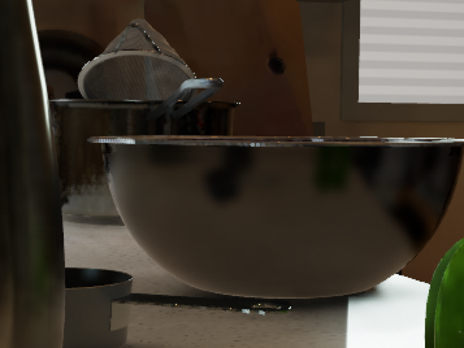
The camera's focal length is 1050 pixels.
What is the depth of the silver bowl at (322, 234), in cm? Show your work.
Physical span: about 15.5 cm
Opposite edges: (119, 215), (443, 218)
Span in pixels = sqrt((443 - 119)^2 + (218 - 215)^2) = 324 px
Distance from the camera = focal length * physical span / span in pixels = 1050 * 15.5 / 324 = 50.2 cm
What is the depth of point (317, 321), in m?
0.458
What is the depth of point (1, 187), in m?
0.267
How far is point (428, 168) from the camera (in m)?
0.479
